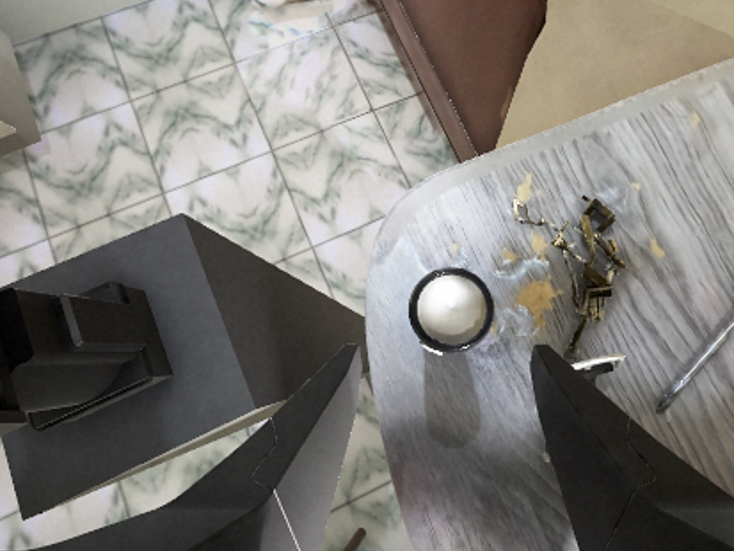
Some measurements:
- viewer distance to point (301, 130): 1.31 m
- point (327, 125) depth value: 1.30 m
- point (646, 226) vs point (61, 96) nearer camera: point (646, 226)
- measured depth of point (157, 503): 1.13 m
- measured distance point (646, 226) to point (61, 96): 1.83 m
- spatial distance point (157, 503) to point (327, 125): 1.25 m
